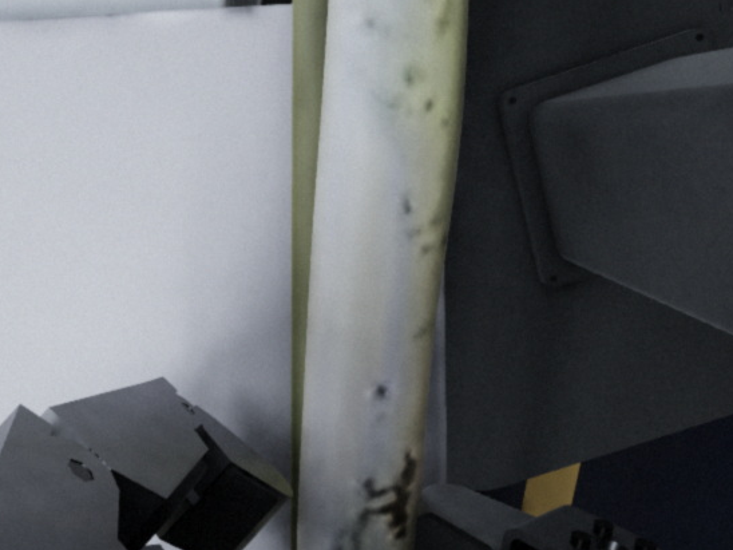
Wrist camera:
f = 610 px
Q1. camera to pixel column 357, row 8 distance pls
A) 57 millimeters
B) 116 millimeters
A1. B

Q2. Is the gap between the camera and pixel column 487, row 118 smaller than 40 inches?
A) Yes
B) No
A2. A

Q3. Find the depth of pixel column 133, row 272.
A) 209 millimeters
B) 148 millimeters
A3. B

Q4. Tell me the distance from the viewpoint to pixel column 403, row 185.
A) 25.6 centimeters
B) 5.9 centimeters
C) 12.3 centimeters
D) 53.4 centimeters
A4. C

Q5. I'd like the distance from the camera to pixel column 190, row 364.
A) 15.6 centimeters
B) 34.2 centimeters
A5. A

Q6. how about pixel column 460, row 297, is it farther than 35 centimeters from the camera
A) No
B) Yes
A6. B

